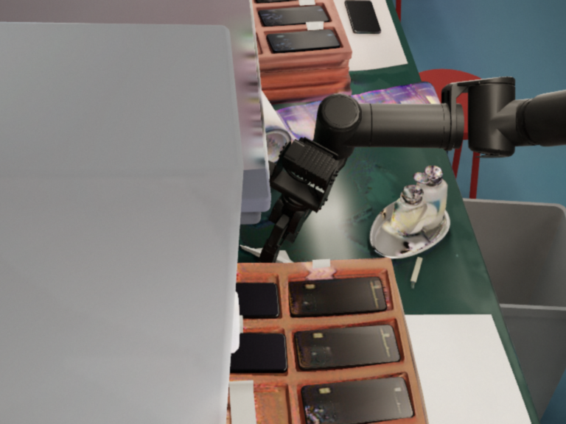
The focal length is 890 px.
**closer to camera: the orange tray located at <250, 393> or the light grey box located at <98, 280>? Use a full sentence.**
Between the orange tray located at <250, 393> and the light grey box located at <98, 280>, the one closer to the camera is the light grey box.

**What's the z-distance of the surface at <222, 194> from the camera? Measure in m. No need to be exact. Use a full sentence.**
In this image, the depth of the surface at <222, 194> is roughly 0.6m.

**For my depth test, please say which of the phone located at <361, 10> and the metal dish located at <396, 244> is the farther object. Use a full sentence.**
Between the phone located at <361, 10> and the metal dish located at <396, 244>, the one lying at greater depth is the phone.

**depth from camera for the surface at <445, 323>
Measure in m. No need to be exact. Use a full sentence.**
The range from the camera to the surface at <445, 323> is 1.6m.

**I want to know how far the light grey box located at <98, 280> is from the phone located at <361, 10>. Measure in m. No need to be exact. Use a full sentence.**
The real-world distance between the light grey box located at <98, 280> and the phone located at <361, 10> is approximately 1.9m.

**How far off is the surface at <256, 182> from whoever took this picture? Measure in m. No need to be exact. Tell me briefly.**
The surface at <256, 182> is at a depth of 0.9m.

